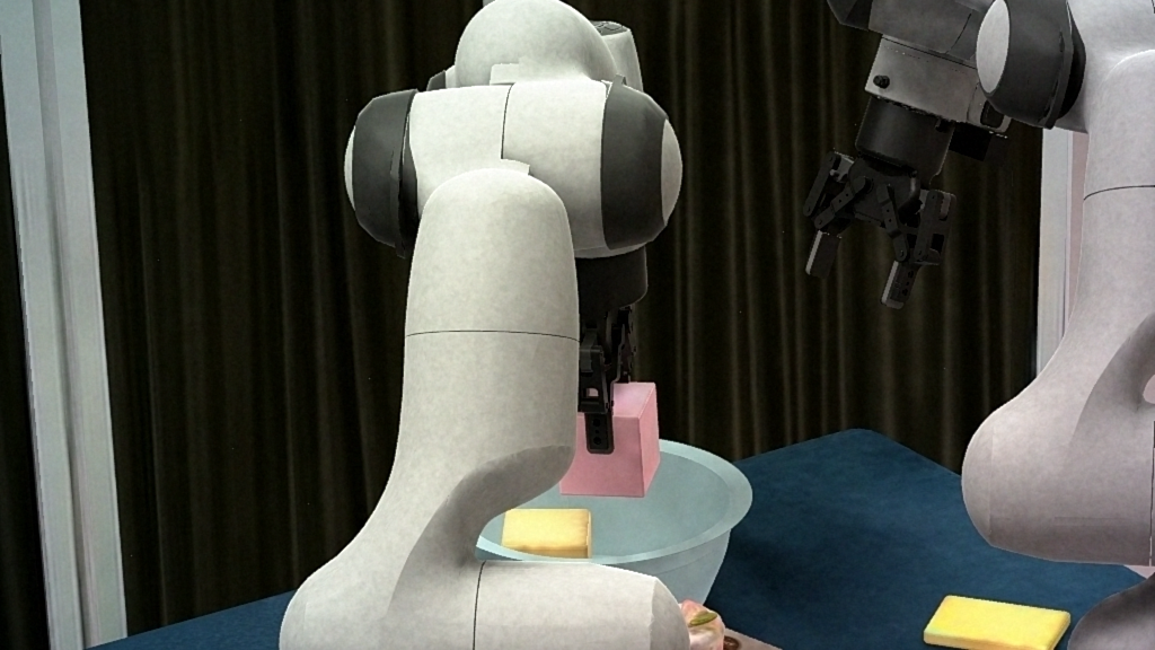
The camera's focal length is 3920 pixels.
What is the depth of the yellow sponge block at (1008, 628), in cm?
317.2
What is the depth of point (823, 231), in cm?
331.5
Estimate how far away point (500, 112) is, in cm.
253.3
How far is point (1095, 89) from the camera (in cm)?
271.6
